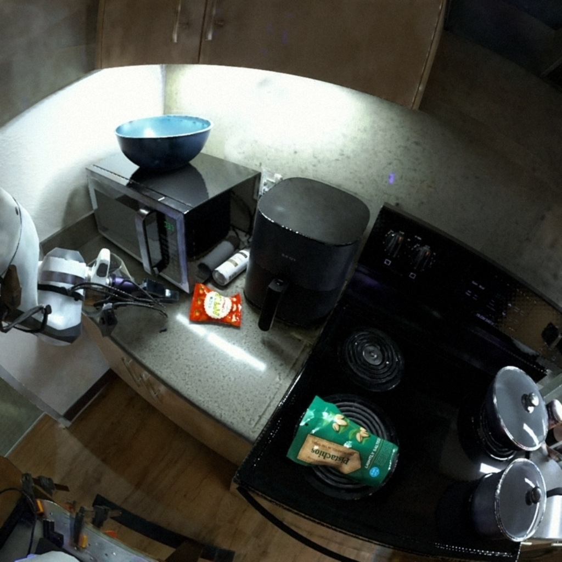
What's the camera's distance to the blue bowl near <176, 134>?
784 millimetres
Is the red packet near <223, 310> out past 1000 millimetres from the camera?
no
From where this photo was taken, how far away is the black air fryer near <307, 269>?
609 millimetres
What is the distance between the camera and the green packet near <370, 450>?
433 millimetres
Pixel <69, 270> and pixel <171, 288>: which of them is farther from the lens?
pixel <171, 288>
